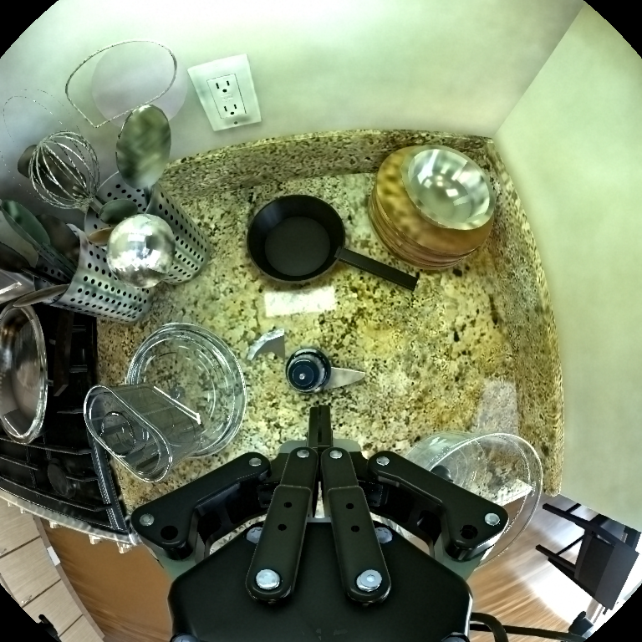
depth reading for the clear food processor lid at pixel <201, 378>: 37.3 centimeters
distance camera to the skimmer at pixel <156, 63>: 11.7 centimeters
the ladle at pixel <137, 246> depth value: 20.2 centimeters
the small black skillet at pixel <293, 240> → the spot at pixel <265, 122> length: 18.8 centimeters
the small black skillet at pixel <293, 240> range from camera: 43.7 centimeters
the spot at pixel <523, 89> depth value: 23.9 centimeters
